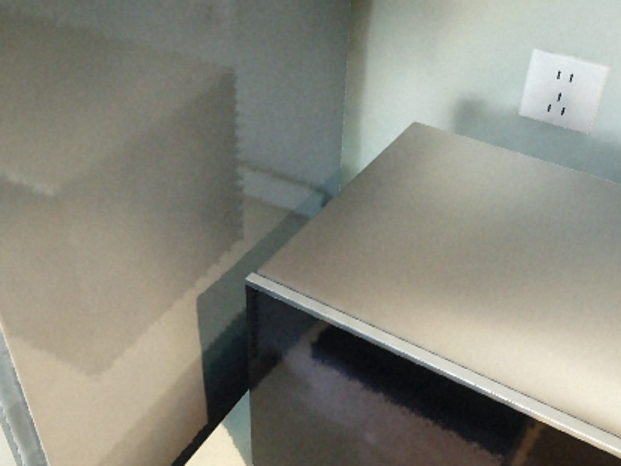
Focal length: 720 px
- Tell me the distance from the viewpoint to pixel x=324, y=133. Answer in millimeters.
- 919 mm
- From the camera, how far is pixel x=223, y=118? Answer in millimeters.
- 700 mm
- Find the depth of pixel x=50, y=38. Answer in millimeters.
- 479 mm
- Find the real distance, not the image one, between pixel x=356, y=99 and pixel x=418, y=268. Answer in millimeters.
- 445 mm
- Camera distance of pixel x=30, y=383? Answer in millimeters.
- 579 mm
